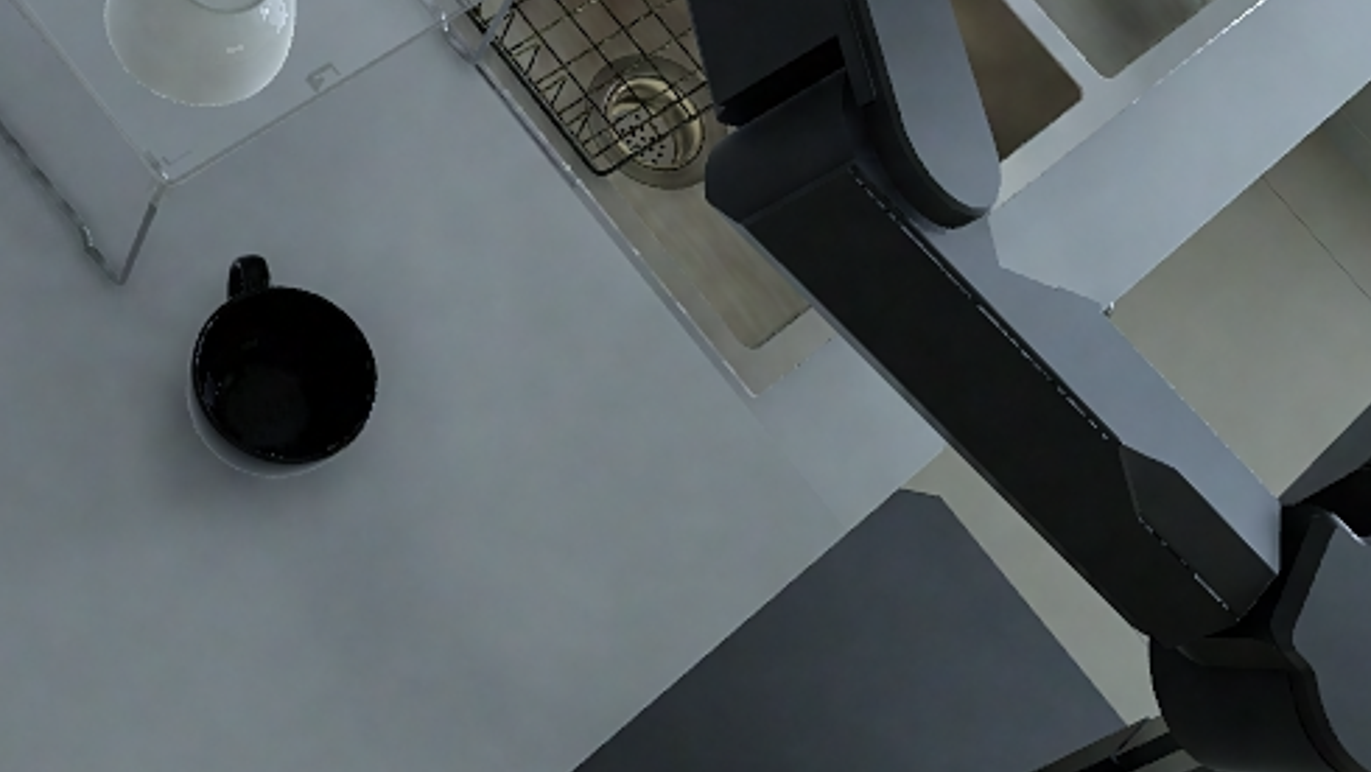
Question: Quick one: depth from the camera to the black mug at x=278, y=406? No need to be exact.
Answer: 4 feet.

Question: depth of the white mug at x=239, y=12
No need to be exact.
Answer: 4 feet.

